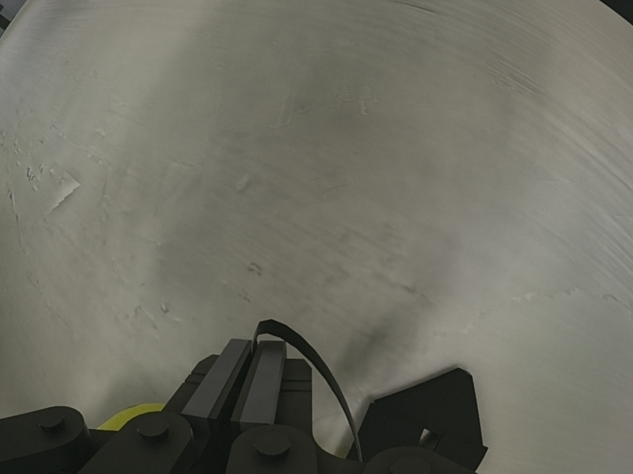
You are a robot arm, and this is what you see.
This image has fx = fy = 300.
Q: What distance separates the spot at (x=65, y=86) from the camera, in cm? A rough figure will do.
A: ~17 centimeters
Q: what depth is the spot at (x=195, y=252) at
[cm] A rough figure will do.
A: ~13 centimeters
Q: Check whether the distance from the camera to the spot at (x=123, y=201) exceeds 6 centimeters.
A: yes
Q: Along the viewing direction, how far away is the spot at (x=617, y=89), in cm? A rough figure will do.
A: ~10 centimeters
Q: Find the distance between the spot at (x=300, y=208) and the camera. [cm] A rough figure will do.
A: ~13 centimeters
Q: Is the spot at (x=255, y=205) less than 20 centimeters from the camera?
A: yes
